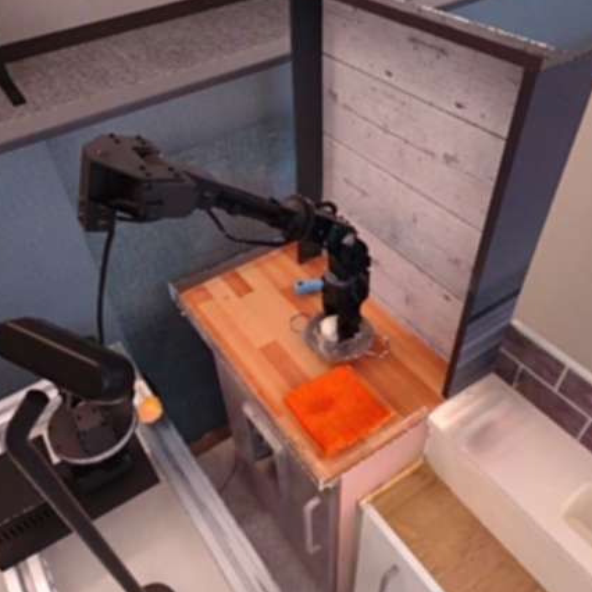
Query: How far does the orange cloth seen at (339, 400) lie from the point of view of this shot?
Result: Around 69.2 centimetres.
Query: Give me the depth of point (31, 168).
Result: Its depth is about 68.7 centimetres.
Query: In three-dimensional space, how far apart are the silver metal wok seen at (310, 336) and the orange cloth seen at (339, 400)?
Result: That's roughly 11.7 centimetres.
